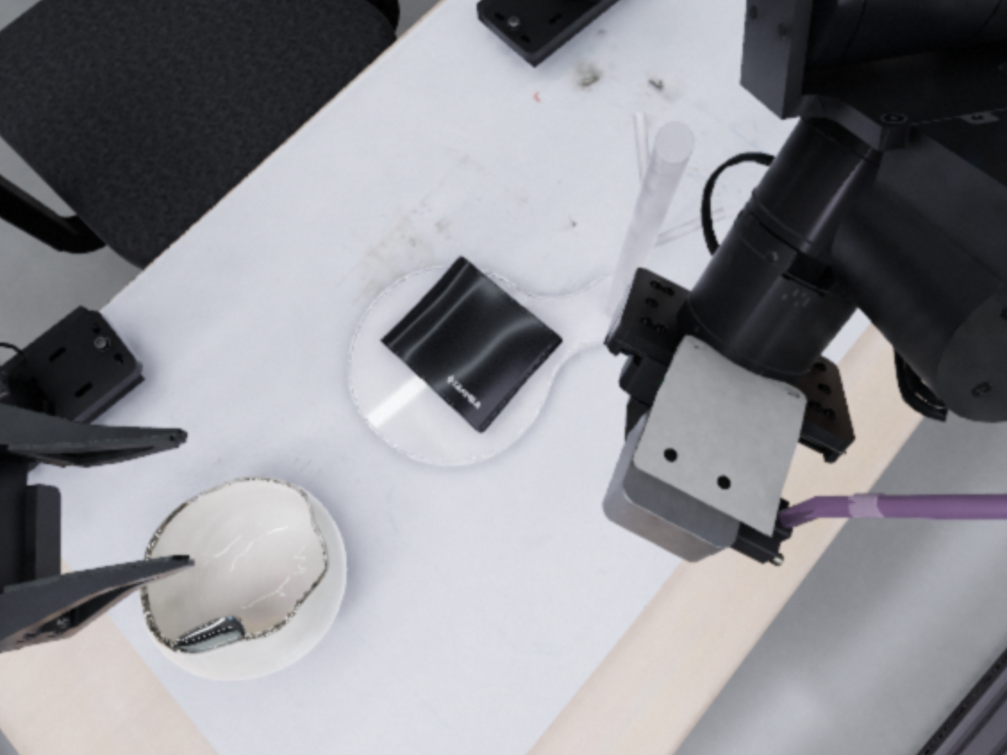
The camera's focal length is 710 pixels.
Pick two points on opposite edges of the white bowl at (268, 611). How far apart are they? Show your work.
Real size ≈ 13.4 cm
Edge pixels: (242, 476), (242, 679)
Size in the image = 679 − 476 = 203 px
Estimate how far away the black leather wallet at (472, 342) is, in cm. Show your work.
Real size ≈ 11.0 cm
Edge pixels: (422, 298), (521, 385)
Size in the image = √((521 − 422)² + (385 − 298)²) = 132 px
Distance from the camera = focal length × real size / size in the image = 710 × 11.0 / 132 = 59.2 cm
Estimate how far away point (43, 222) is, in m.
0.863
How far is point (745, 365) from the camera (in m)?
0.276
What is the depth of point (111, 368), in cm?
56.3
